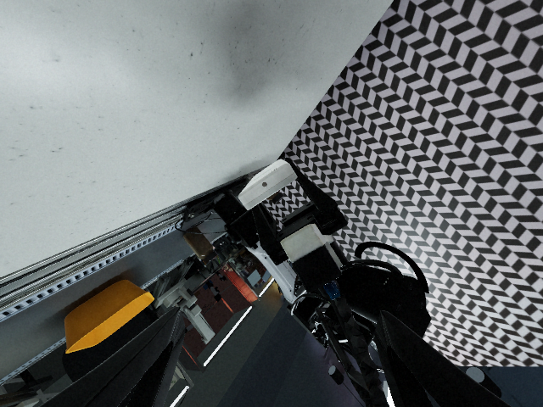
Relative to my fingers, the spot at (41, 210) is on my left.
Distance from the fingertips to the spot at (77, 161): 0.221 meters.
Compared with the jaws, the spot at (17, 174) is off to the left.
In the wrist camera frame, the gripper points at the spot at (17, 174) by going up.
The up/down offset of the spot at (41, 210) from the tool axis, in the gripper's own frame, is 0.008 meters up.
